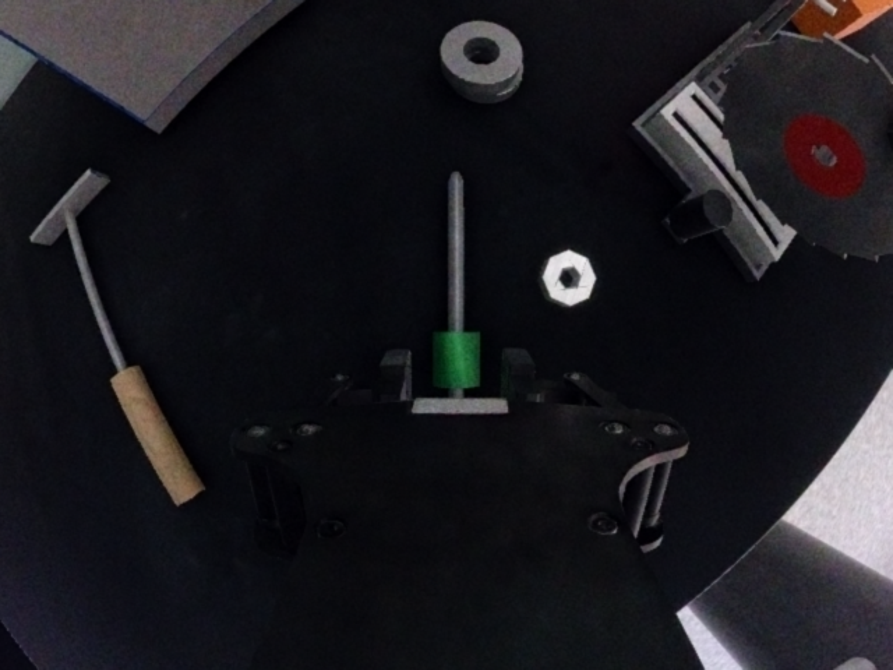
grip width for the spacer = 24 millimeters.
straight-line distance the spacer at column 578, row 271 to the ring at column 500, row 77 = 90 millimeters.
